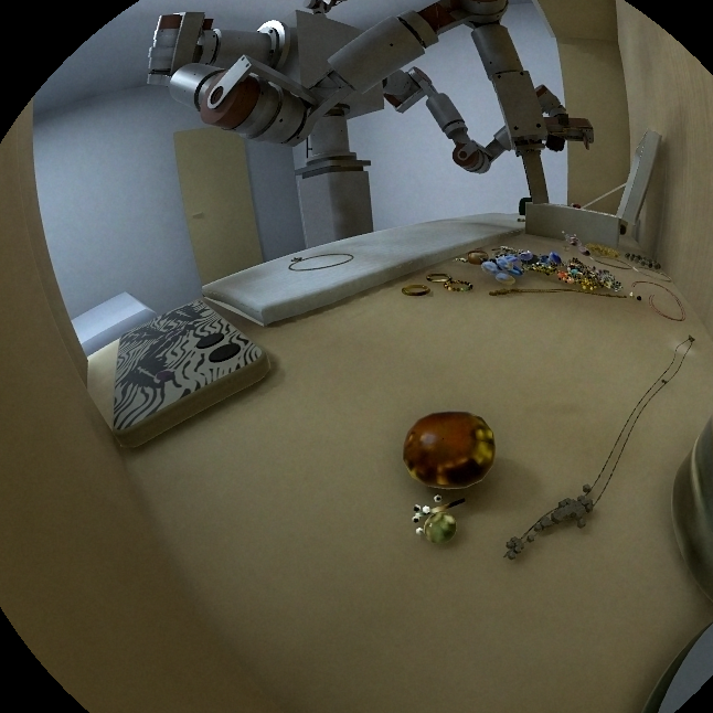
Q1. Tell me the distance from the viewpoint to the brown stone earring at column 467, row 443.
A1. Relative to the camera, the brown stone earring at column 467, row 443 sits at a depth of 6.6 cm.

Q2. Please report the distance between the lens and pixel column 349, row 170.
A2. Seen from the camera, pixel column 349, row 170 lies at a depth of 68.3 cm.

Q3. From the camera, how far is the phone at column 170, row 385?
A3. The distance from the camera to the phone at column 170, row 385 is 12.1 cm.

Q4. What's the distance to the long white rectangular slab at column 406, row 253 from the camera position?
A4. From where the picture was taken, the long white rectangular slab at column 406, row 253 is about 27.7 cm away.

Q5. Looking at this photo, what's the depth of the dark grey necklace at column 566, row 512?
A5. Along the camera's viewing axis, the dark grey necklace at column 566, row 512 is 5.5 cm out.

